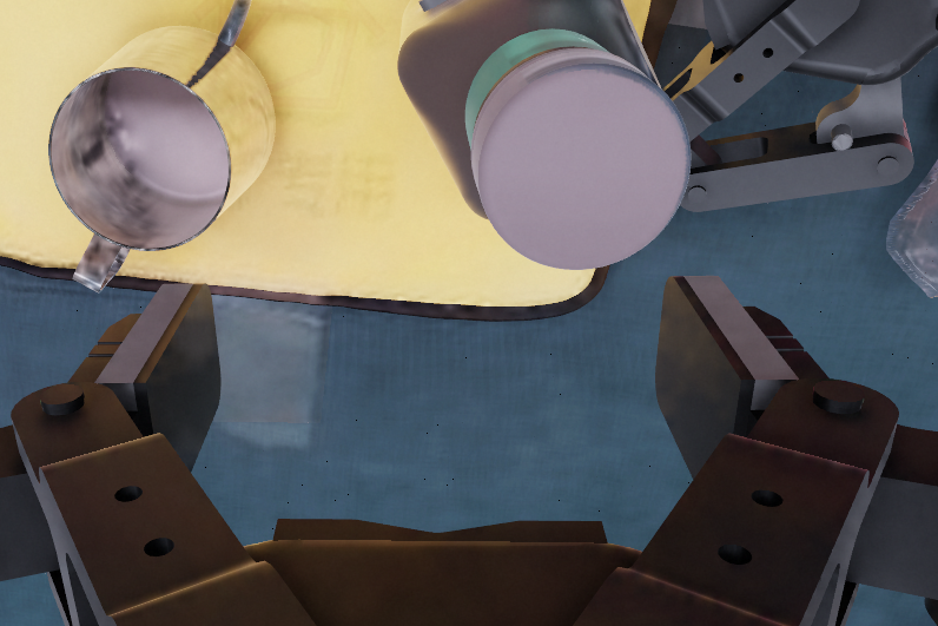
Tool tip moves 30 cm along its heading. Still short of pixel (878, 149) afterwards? No.
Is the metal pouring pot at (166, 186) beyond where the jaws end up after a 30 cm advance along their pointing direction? No.
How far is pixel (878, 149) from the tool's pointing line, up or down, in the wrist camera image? Up: 0.4 cm.
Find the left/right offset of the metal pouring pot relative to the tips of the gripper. Left: 10.9 cm.
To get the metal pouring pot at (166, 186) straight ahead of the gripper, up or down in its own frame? Down.
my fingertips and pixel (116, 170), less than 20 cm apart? No.
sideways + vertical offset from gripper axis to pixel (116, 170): Left: 12.7 cm, then down: 3.9 cm.
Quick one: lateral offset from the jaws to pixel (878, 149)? Right: 11.7 cm.
